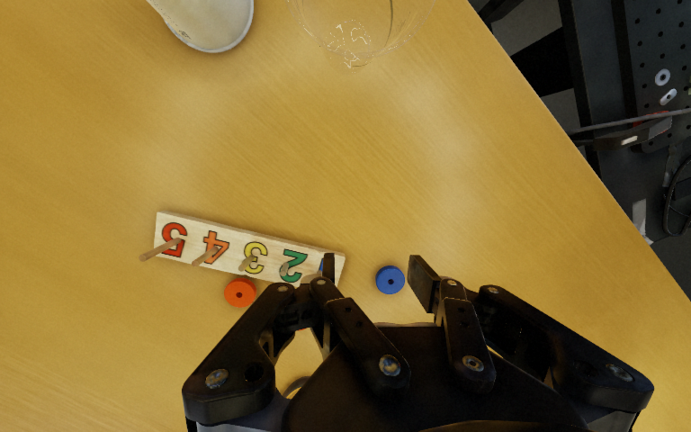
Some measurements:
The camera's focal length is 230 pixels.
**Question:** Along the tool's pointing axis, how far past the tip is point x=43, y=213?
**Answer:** 0.118 m

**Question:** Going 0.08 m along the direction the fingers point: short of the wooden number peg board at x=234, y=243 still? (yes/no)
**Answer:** yes

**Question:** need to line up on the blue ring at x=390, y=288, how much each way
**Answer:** right 0.046 m, then down 0.089 m

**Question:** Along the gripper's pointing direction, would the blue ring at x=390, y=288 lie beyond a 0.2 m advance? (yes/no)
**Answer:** no

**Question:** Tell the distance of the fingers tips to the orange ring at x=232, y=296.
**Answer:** 0.206 m

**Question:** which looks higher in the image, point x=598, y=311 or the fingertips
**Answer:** the fingertips

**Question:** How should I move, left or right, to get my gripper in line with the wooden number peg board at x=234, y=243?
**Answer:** left

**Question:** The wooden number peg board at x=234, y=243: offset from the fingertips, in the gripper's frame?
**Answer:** left 0.139 m, then down 0.022 m, then forward 0.104 m

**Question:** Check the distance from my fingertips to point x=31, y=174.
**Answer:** 0.370 m

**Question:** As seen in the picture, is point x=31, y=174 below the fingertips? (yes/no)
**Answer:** no

